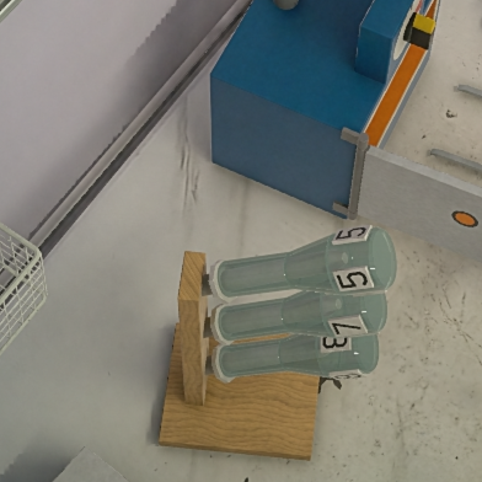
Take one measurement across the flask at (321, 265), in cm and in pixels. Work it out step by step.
Physical span ~ 13.4 cm
Edges: (217, 278), (395, 256)
Span in the image = sqrt((395 - 217)**2 + (278 - 256)**2) = 179 px
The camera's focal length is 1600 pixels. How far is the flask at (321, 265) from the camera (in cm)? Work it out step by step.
Distance from the camera = focal length * physical span / span in the image = 1600 * 13.4 / 179 = 119.8 cm
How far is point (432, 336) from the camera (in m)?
1.435
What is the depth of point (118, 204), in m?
1.474
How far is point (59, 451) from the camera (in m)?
1.357
